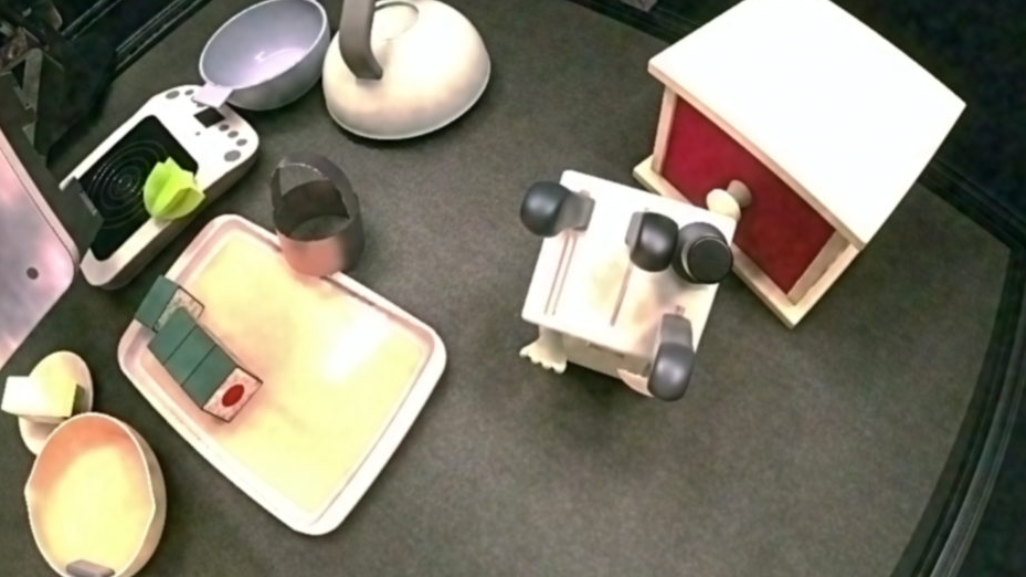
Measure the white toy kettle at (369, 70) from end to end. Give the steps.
True span: about 12.2 cm
Edges: (327, 107), (447, 5)
Span in the image = sqrt((447 - 327)^2 + (107 - 5)^2) = 157 px
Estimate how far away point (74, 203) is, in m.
0.089
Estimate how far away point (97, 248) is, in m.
0.393
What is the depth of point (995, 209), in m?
0.288
